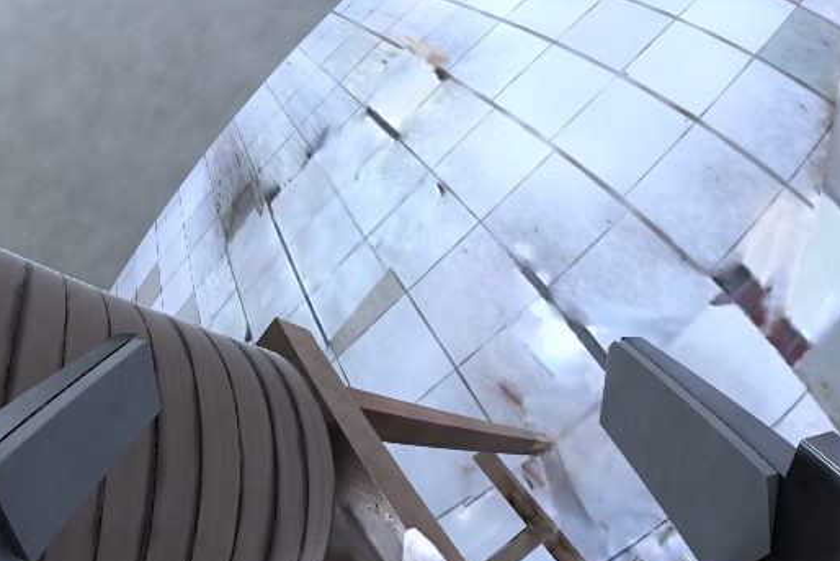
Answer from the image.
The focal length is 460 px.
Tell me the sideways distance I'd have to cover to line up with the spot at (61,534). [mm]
left 129 mm
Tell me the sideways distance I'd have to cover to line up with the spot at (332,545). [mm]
left 37 mm
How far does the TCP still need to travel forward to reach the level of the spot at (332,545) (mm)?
~176 mm
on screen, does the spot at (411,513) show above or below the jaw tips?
below
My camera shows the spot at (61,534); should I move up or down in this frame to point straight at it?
down
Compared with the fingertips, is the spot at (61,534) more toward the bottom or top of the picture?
bottom
